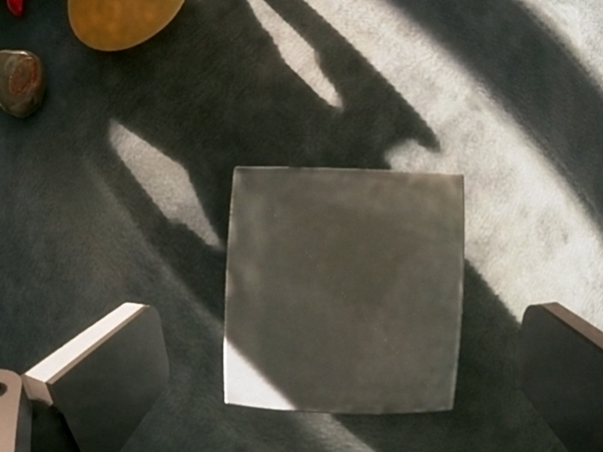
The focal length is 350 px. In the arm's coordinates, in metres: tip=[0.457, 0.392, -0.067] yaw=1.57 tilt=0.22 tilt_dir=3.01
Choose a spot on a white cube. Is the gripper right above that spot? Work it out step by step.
White cube: pixel (317, 331)
Spot straight below the gripper: (340, 330)
Gap right in the picture: about -0.006 m
Gap up in the picture: about -0.001 m
Picture right, in the arm's axes = (cos(yaw), sin(yaw)) = (cos(1.57), sin(1.57)) = (0.001, 1.000)
Picture up, in the arm's axes = (-sin(yaw), cos(yaw)) = (-1.000, 0.001)
Move = gap right * picture right + gap up * picture up = -0.006 * (0.001, 1.000) + (-0.001) * (-1.000, 0.001) = (0.001, -0.006) m
Target = tip + move = (0.457, 0.392) + (0.001, -0.006) = (0.458, 0.386) m
Length of the move = sqrt(0.001^2 + (-0.006)^2) = 0.006 m
Lined up (within 0.02 m)? 0.006 < 0.02, so yes
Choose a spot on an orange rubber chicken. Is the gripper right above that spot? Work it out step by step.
Orange rubber chicken: pixel (13, 3)
Spot straight below the gripper: (340, 330)
Gap right in the picture: about -0.256 m
Gap up in the picture: about 0.204 m
Picture right, in the arm's axes = (cos(yaw), sin(yaw)) = (cos(1.57), sin(1.57)) = (0.001, 1.000)
Picture up, in the arm's axes = (-sin(yaw), cos(yaw)) = (-1.000, 0.001)
Move = gap right * picture right + gap up * picture up = -0.256 * (0.001, 1.000) + 0.204 * (-1.000, 0.001) = (-0.204, -0.256) m
Target = tip + move = (0.457, 0.392) + (-0.204, -0.256) = (0.253, 0.136) m
Length of the move = sqrt((-0.204)^2 + (-0.256)^2) = 0.327 m
Lined up (within 0.02 m)? 0.327 >= 0.02, so no
